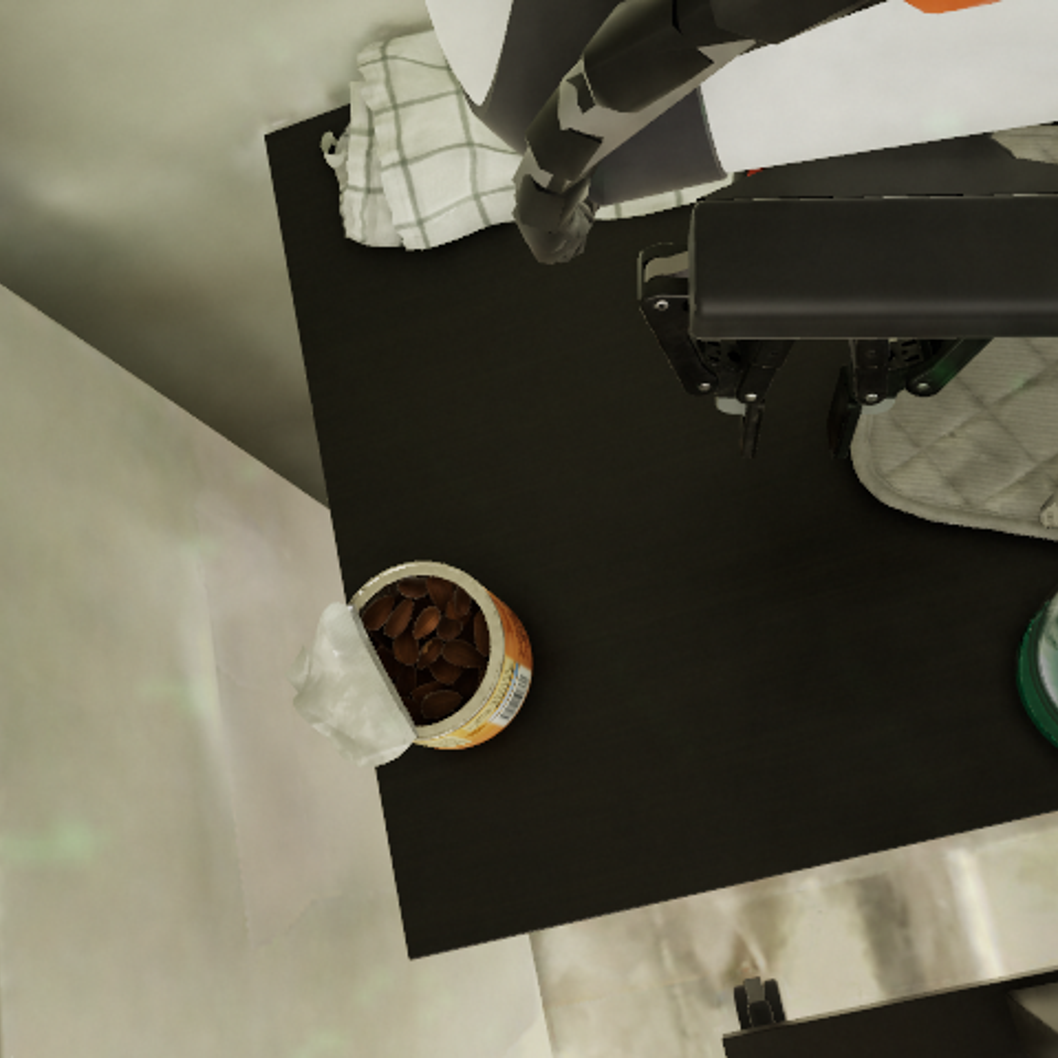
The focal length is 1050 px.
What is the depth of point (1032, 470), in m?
0.50
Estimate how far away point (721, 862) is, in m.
0.50
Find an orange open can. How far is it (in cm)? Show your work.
Pixel: (320, 673)
Opposite edges: (335, 749), (491, 593)
Span in pixels = sqrt((491 - 335)^2 + (749 - 593)^2) = 221 px
Real span ≈ 10.4 cm
Depth = focal length * real span / span in pixels = 1050 * 10.4 / 221 = 49.4 cm
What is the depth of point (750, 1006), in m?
1.09
